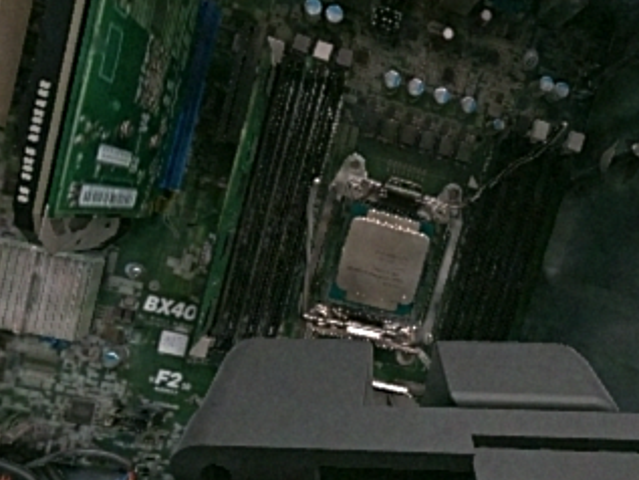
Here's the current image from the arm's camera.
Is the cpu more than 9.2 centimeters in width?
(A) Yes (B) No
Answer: B
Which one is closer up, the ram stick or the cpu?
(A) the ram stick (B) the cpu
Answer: A
